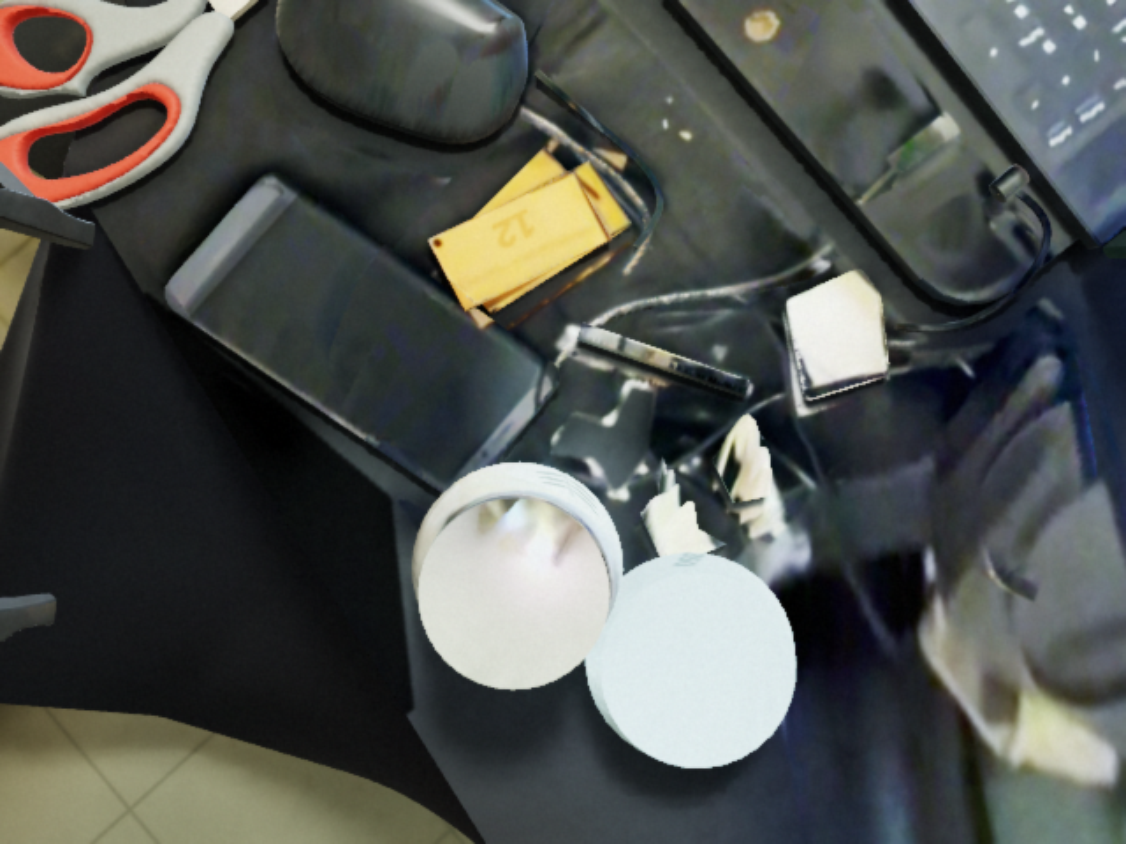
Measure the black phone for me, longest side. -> around 155 millimeters
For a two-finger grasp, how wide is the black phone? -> around 74 millimeters
